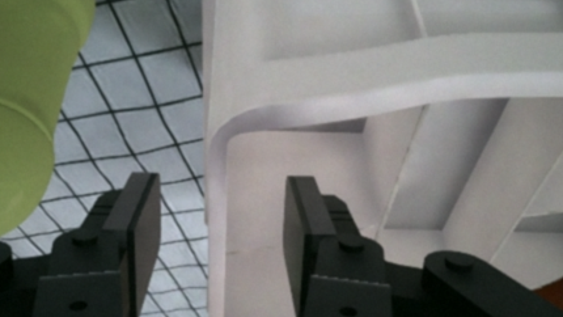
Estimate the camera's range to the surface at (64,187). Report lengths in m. The depth is 0.535 m.
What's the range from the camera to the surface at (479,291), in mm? Roughly 103 mm.
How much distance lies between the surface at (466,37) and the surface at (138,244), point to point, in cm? About 9.1 cm.
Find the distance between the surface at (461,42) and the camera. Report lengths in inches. Somewhere near 5.8 in.
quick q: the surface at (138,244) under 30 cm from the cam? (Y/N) Y
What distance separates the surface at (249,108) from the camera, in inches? 5.0 in.
